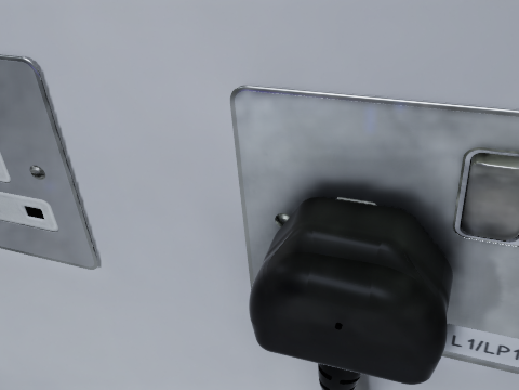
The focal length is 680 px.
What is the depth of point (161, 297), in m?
0.244
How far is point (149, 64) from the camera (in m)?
0.177
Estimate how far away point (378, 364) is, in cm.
17.8
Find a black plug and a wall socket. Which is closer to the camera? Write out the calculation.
Black plug: pixel (328, 314), depth ≈ 17.3 cm
Wall socket: pixel (7, 152), depth ≈ 22.3 cm
Depths: 17.3 < 22.3
Closer to the camera: black plug
